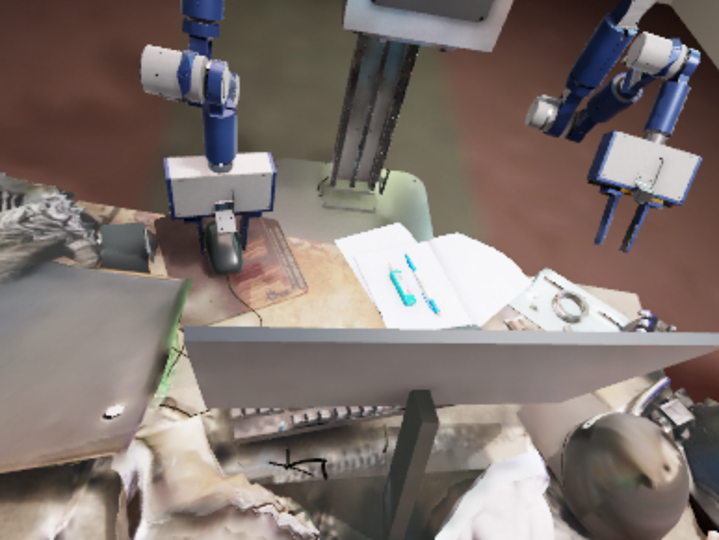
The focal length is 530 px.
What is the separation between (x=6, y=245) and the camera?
29.45 inches

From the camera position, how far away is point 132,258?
34.35 inches

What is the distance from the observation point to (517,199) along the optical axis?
2.371 m

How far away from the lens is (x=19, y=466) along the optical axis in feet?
1.963

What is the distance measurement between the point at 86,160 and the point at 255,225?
138.4cm

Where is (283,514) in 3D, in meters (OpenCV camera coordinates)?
(-0.094, 0.304, 0.640)

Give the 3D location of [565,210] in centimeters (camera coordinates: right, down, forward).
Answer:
(91.4, -26.0, 238.8)

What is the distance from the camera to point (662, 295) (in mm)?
2174

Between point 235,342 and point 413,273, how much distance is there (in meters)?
0.601

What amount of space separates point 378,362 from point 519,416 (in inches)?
17.69

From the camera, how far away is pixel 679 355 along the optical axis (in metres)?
0.525

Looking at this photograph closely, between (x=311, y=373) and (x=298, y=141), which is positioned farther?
(x=298, y=141)

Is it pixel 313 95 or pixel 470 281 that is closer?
pixel 470 281

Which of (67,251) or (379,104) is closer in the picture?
(67,251)

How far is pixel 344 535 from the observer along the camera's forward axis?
674 millimetres

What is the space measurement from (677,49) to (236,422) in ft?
2.930

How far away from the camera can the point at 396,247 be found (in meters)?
1.004
